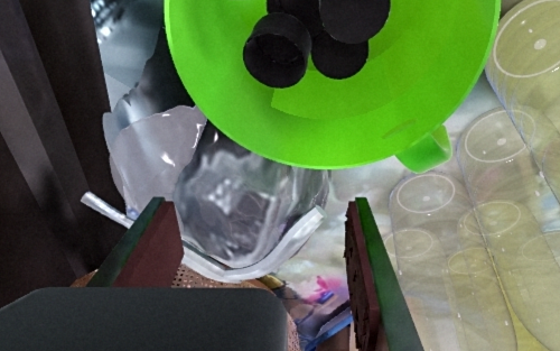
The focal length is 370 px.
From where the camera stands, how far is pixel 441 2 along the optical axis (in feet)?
0.57

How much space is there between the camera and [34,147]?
1.719 ft

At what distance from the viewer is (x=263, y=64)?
209 millimetres

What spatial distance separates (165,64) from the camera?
0.21m

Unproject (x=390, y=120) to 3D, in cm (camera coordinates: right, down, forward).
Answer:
(5.6, -2.7, 18.3)

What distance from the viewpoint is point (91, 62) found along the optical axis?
71.6cm

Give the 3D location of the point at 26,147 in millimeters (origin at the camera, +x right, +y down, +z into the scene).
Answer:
(-339, -37, 525)

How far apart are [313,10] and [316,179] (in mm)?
102

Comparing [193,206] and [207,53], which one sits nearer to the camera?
[207,53]

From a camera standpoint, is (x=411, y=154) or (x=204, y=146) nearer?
(x=411, y=154)

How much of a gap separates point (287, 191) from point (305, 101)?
54 mm

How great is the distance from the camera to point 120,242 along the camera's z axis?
96mm

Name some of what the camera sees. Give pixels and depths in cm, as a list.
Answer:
- black cap [285,56]: 20.9 cm

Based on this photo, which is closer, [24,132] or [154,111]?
[154,111]

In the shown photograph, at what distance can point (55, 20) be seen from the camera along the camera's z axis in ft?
1.99

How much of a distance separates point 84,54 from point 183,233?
0.59m

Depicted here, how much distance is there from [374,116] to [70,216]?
0.58 m

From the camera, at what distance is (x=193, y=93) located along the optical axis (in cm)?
15.9
